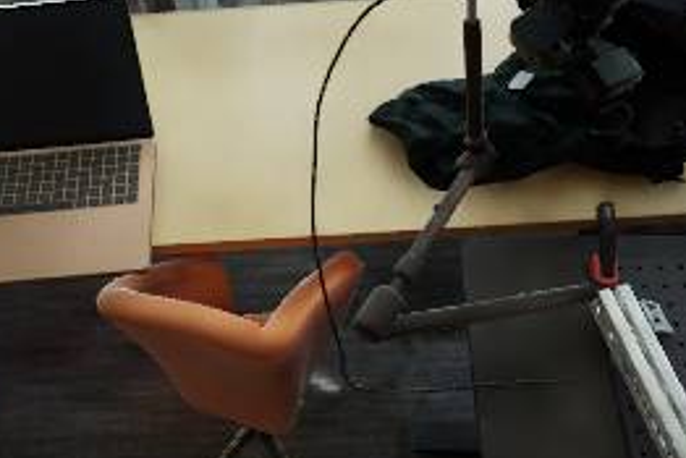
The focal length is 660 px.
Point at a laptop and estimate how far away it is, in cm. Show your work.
Position in the image: (43, 82)
Edges: (12, 5), (40, 282)
Size in the image = sqrt((40 - 12)**2 + (282 - 5)**2) = 278 px
True size ~ 37.2 cm
Depth = focal length * true size / size in the image = 660 * 37.2 / 278 = 88.3 cm
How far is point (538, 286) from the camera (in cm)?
85.3
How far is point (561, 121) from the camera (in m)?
0.902
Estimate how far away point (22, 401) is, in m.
1.603
